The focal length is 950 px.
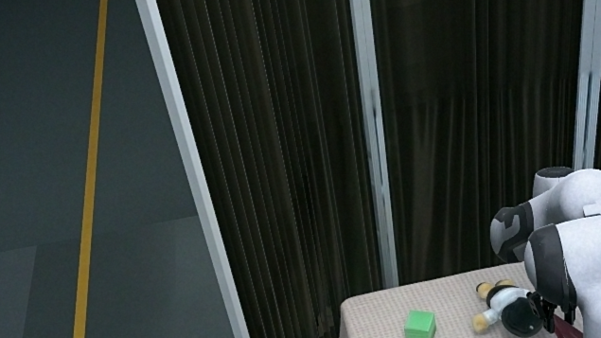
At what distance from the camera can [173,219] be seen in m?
3.52

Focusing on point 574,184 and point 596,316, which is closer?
point 596,316

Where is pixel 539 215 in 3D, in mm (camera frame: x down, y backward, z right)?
(72, -1460, 370)

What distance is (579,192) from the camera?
131.6cm

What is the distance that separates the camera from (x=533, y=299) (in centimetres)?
179.0

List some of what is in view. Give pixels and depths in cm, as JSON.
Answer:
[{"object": "green cube", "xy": [417, 332], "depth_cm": 197.5}]

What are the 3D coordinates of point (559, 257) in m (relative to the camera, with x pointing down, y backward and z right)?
(0.116, -1.237, 0.342)

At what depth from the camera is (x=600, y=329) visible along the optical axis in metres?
1.19

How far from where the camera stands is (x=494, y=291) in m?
2.03

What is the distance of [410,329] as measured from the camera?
1975mm

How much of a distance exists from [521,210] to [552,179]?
21.7 cm

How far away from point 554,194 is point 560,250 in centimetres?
15.6

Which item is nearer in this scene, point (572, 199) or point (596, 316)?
point (596, 316)

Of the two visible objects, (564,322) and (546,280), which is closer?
(546,280)

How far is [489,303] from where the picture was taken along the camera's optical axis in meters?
2.02

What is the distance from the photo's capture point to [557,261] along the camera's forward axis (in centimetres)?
123.7

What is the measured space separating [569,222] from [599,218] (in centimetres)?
4.0

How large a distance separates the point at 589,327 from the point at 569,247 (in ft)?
0.35
